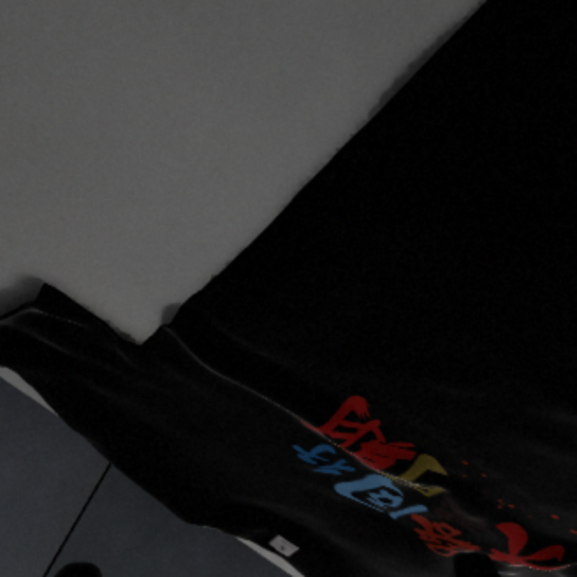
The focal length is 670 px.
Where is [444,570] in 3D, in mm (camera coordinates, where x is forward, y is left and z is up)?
(528, -128, -232)

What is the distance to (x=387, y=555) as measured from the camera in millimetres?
541

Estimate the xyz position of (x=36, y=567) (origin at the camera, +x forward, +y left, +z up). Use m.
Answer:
(0.669, 0.254, -0.282)

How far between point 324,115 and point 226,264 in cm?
11.3

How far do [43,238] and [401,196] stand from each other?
22.0 cm

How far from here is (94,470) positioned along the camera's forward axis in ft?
2.412

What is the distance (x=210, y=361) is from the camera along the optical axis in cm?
40.0

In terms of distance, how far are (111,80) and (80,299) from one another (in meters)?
0.182

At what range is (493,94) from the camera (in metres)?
0.223

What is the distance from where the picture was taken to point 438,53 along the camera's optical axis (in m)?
0.219

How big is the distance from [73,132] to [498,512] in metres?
0.343

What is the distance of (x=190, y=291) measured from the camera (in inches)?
14.82

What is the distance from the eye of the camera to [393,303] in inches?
12.52

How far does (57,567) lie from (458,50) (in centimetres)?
66.1

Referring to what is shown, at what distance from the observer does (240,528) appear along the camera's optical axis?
1.976 feet

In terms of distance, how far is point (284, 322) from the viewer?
1.164 ft

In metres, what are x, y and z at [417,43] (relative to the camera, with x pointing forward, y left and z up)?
(0.222, -0.042, 0.077)
